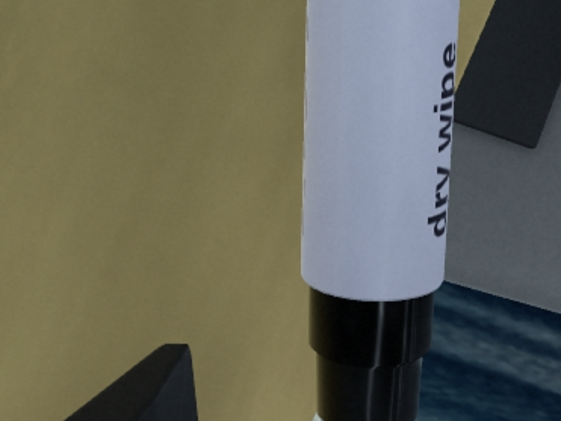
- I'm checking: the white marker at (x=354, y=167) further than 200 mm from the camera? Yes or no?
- no
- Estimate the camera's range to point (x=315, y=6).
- I'd estimate 11.3 cm.
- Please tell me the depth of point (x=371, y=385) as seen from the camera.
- Estimated at 12.2 cm.
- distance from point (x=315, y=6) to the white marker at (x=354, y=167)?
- Best guess: 1.8 cm.
